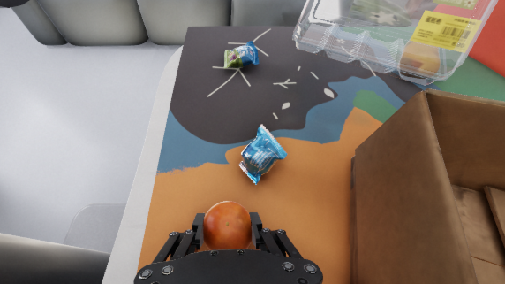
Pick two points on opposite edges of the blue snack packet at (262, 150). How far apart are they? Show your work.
Actual span ≈ 4.7 cm
Edge pixels: (242, 169), (275, 139)
Apparent span = √((275 − 242)² + (169 − 139)²) = 45 px
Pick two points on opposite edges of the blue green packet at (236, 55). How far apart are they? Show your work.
Actual span ≈ 5.1 cm
Edge pixels: (224, 59), (257, 51)
Apparent span = √((257 − 224)² + (59 − 51)²) = 34 px
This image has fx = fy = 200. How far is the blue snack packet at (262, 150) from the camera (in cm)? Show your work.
Distance = focal length × actual span ÷ apparent span = 200 × 4.7 ÷ 45 = 20.9 cm
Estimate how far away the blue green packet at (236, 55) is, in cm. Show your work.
Distance = focal length × actual span ÷ apparent span = 200 × 5.1 ÷ 34 = 30.0 cm
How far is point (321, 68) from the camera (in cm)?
31.2
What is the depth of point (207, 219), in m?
0.156
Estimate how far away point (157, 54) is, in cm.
153.6
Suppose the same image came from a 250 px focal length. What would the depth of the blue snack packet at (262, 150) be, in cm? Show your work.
Distance = focal length × actual span ÷ apparent span = 250 × 4.7 ÷ 45 = 26.1 cm
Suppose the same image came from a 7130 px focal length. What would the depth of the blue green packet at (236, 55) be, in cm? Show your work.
Distance = focal length × actual span ÷ apparent span = 7130 × 5.1 ÷ 34 = 1069.5 cm
